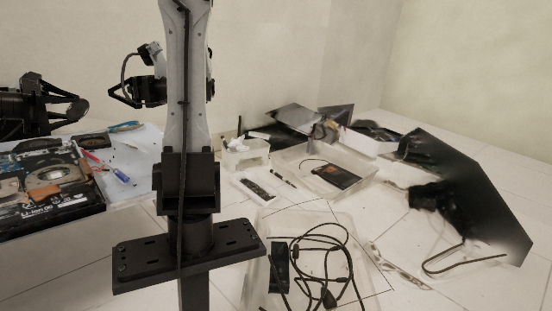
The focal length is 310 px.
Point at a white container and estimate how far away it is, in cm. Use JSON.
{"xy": [262, 149], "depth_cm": 129.8}
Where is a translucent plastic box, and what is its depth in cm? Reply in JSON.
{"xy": [323, 189], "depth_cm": 120.7}
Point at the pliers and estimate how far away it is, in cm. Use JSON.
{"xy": [122, 127], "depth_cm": 87.5}
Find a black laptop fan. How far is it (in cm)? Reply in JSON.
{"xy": [99, 141], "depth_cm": 80.4}
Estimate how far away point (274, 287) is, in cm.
72.6
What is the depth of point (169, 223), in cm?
41.3
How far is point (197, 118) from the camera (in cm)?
39.5
